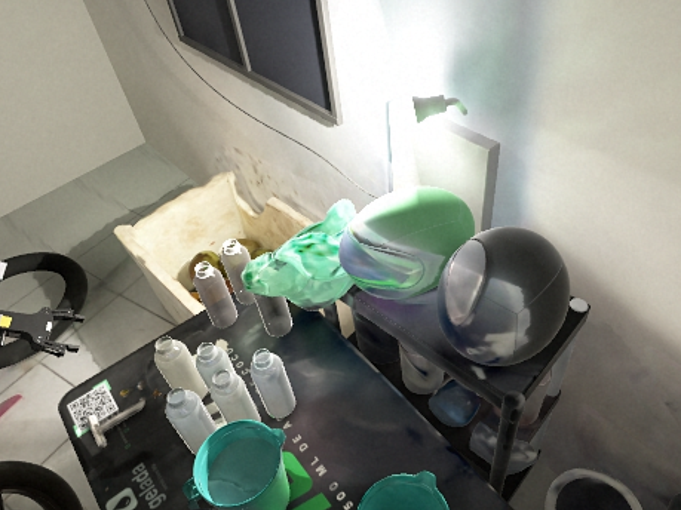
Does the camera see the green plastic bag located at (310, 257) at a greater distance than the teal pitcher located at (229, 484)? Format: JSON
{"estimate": true}
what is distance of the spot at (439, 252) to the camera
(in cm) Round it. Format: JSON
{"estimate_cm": 105}
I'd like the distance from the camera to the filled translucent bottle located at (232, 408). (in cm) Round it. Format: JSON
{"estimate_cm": 108}
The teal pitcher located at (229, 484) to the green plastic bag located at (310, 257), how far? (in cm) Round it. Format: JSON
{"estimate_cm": 47}
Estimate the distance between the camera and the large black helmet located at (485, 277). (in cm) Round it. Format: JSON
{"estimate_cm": 91}
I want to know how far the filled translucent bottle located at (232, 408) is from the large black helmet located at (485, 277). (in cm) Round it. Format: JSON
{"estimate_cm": 57}
